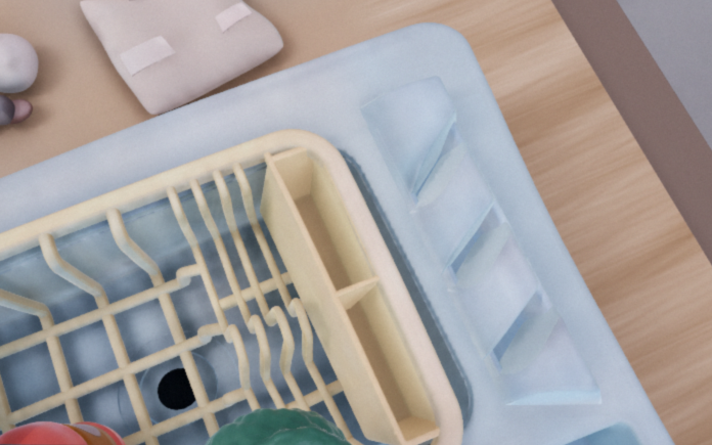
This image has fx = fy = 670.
the surface at (193, 292) vs the yellow dish rack @ (386, 323), which is further away Answer: surface at (193, 292)
Need to know if the surface at (327, 302) is further from the camera than the surface at (13, 432). Answer yes or no. Answer: Yes.
How much is the distance from the surface at (409, 40) to the yellow dish rack @ (386, 323)? Report lengths in meters. Answer: 0.111
If I drew a straight line from the surface at (193, 292) to the surface at (308, 250), how long would it be? Report lengths in meters. Answer: 0.078
Compute the depth of the surface at (308, 250) in camera coordinates. Report lengths in meters. Answer: 0.233
